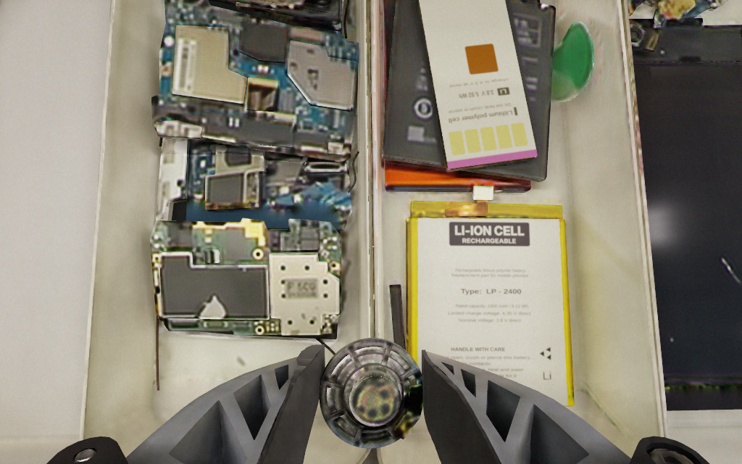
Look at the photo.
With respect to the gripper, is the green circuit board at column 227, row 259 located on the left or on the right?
Left.
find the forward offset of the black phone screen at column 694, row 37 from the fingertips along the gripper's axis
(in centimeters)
Roughly 8.9 cm.
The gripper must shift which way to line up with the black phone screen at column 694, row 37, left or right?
Right.
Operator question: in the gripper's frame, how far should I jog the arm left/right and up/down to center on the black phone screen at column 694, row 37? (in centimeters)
Right: 14.4 cm and up: 11.4 cm.
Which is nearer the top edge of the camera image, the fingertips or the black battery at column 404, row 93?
The black battery at column 404, row 93.
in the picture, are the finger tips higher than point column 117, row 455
Yes.
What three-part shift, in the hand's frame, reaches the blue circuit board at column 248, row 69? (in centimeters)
Left: 4.5 cm, up: 9.4 cm and forward: 6.0 cm.
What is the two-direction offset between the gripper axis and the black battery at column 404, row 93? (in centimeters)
Right: 1.4 cm and up: 8.7 cm.
